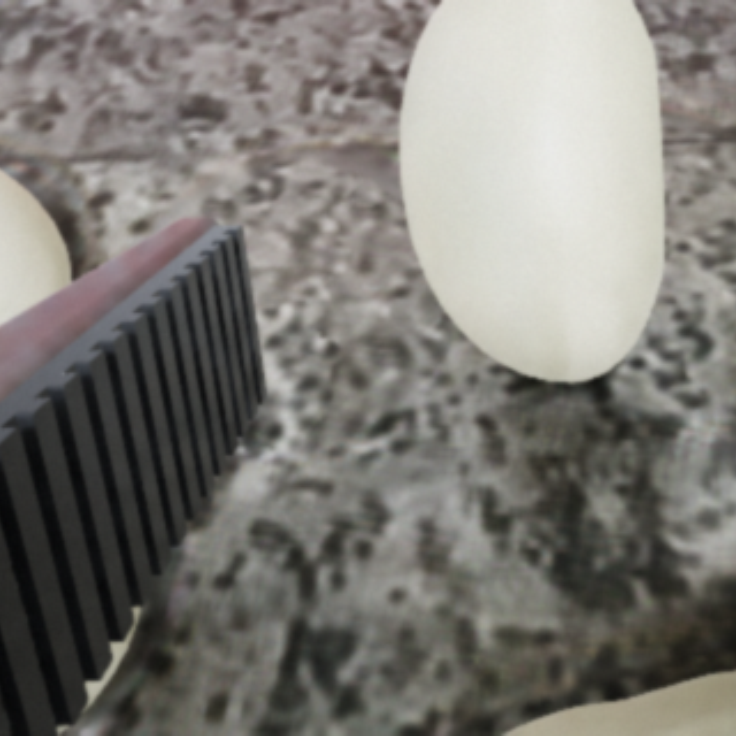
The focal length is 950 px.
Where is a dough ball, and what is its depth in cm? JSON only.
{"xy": [518, 146], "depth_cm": 12.0}
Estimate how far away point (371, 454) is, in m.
0.159
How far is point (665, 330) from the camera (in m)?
0.171
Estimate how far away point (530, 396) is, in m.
0.164
